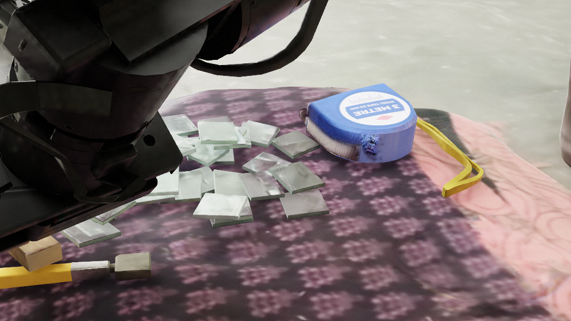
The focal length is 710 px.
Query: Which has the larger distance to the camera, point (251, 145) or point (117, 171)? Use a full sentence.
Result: Comparing point (117, 171) and point (251, 145), the more distant object is point (251, 145).
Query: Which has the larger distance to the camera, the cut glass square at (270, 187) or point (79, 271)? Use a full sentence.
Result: Comparing point (79, 271) and the cut glass square at (270, 187), the more distant object is the cut glass square at (270, 187).
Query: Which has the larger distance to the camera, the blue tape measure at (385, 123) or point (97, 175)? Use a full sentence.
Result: Comparing point (97, 175) and the blue tape measure at (385, 123), the more distant object is the blue tape measure at (385, 123).
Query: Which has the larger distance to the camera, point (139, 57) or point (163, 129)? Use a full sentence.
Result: Comparing point (163, 129) and point (139, 57), the more distant object is point (163, 129).
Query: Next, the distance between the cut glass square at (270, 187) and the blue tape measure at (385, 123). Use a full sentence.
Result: The estimated distance from the blue tape measure at (385, 123) to the cut glass square at (270, 187) is 9.4 cm.
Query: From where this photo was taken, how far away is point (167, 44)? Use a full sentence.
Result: Seen from the camera, point (167, 44) lies at a depth of 23.5 cm.
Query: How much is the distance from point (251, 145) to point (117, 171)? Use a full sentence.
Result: A straight line from point (251, 145) to point (117, 171) would be 21.7 cm long.
